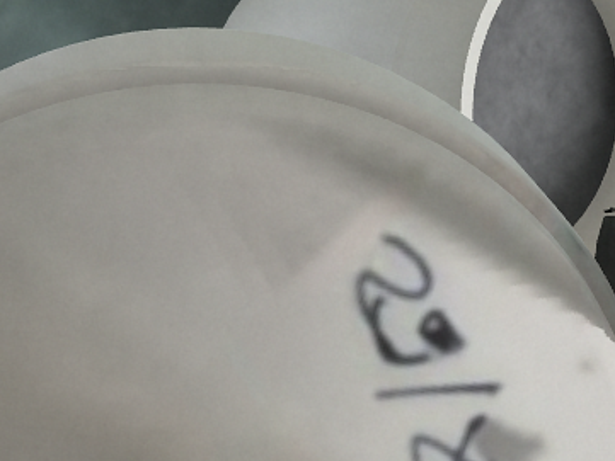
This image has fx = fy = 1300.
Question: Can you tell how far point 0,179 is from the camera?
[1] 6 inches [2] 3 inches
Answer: 2

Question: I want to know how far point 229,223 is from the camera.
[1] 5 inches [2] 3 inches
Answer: 2

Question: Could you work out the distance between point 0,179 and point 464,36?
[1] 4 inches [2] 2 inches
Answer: 1

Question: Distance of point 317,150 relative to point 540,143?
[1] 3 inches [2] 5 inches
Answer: 2

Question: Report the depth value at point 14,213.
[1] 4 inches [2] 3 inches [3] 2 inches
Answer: 2

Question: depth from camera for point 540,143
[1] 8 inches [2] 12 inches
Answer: 1

